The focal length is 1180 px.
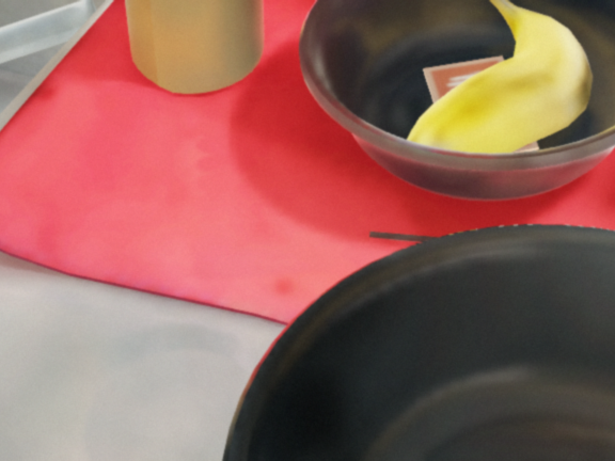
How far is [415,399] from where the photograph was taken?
0.408 metres

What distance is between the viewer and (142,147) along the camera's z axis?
668mm

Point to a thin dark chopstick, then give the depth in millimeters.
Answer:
(392, 237), 604 millimeters

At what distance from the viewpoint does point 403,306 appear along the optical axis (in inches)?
15.40

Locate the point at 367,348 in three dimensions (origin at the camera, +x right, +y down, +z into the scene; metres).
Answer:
(0.020, 0.039, 0.388)

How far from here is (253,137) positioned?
2.197 ft

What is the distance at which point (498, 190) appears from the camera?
1.968ft

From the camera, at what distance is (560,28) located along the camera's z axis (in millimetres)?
674

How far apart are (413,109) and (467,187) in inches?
3.51

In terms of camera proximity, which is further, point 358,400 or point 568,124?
point 568,124

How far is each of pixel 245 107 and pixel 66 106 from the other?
104mm

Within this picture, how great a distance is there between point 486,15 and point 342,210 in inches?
6.85

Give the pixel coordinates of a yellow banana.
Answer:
[551, 66]

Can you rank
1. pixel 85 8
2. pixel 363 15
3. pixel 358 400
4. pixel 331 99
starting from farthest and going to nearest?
pixel 85 8, pixel 363 15, pixel 331 99, pixel 358 400

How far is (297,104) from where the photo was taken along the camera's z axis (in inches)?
27.09

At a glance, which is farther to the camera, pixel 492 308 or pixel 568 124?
pixel 568 124

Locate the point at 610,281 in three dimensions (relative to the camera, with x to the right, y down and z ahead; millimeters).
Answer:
(101, 17, 396)

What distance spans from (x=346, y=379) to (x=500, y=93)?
28.1cm

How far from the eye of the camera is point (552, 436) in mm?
401
